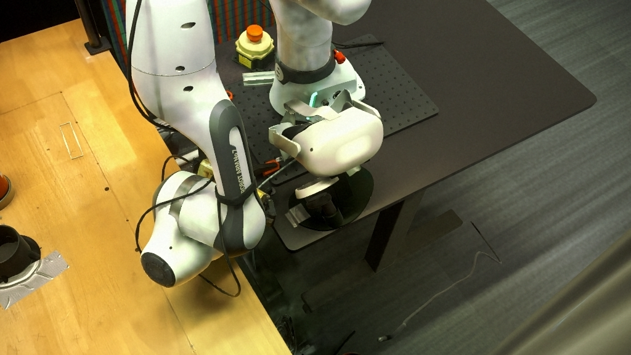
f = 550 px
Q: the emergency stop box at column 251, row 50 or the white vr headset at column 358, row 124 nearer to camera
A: white vr headset
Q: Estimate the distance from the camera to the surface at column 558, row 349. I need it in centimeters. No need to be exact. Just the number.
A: 44
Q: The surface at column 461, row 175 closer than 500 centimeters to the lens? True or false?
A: True
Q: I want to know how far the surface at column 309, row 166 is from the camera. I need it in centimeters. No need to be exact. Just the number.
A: 99
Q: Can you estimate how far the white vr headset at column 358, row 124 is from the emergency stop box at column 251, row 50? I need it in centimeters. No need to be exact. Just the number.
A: 45
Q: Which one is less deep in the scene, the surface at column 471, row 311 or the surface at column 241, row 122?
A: surface at column 241, row 122
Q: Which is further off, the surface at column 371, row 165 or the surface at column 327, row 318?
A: surface at column 327, row 318
